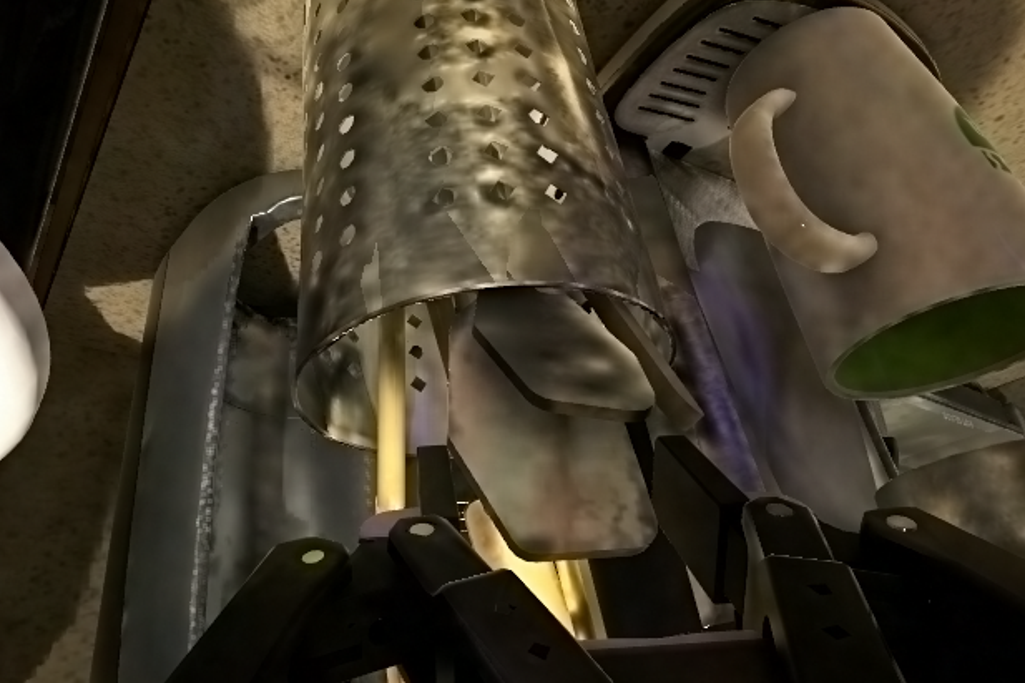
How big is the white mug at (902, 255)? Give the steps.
Physical span ~ 16.4 cm
Endpoints: (753, 50), (989, 375)
Span in pixels = sqrt((989 - 753)**2 + (375 - 50)**2) = 402 px
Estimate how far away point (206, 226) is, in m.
0.38
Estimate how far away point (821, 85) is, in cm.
27.1
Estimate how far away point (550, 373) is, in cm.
13.9
